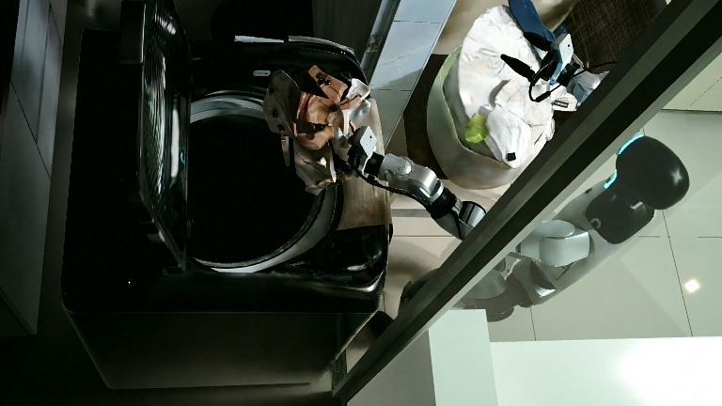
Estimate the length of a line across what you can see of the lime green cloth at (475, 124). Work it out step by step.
Real span ≈ 7.3 cm
Edges: (474, 113), (477, 141)
Span in pixels = √((477 − 474)² + (141 − 113)²) = 28 px
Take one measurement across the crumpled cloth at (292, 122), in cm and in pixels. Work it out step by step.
Real span ≈ 18.2 cm
Edges: (263, 113), (347, 140)
Span in pixels = √((347 − 263)² + (140 − 113)²) = 88 px
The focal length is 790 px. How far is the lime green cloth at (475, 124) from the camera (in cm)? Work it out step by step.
Depth = focal length × real span ÷ span in pixels = 790 × 7.3 ÷ 28 = 206.0 cm
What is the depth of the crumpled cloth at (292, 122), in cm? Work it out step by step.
Depth = focal length × real span ÷ span in pixels = 790 × 18.2 ÷ 88 = 163.4 cm
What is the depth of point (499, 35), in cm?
209.8
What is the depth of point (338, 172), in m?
1.641
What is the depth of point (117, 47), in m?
1.690
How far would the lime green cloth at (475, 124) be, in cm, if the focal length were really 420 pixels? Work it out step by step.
Depth = focal length × real span ÷ span in pixels = 420 × 7.3 ÷ 28 = 109.5 cm
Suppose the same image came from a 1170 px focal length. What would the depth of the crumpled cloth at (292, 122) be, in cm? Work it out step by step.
Depth = focal length × real span ÷ span in pixels = 1170 × 18.2 ÷ 88 = 242.0 cm
